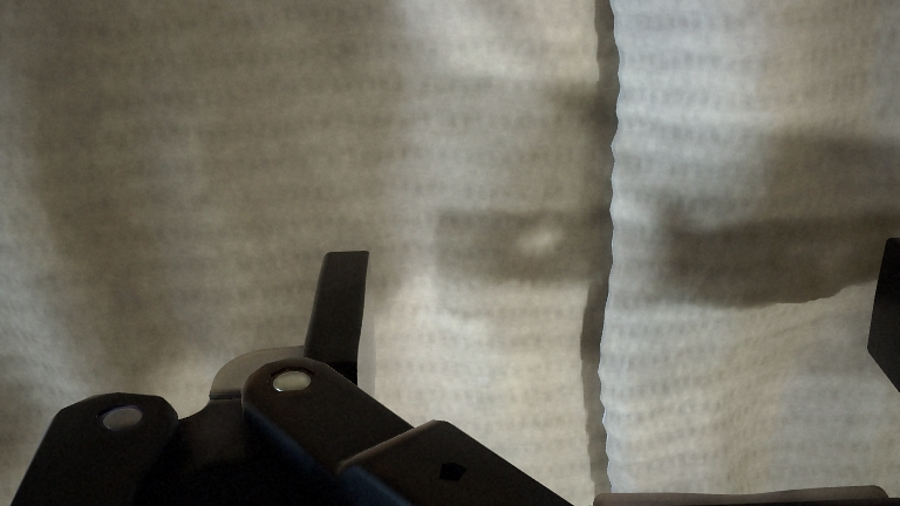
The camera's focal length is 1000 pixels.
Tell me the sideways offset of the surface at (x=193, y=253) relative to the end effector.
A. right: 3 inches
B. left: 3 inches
B
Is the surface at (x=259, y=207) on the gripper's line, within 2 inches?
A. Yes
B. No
B
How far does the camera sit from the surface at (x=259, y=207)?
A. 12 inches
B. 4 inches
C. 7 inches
C
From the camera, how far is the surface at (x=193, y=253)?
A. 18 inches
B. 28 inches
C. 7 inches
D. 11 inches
C
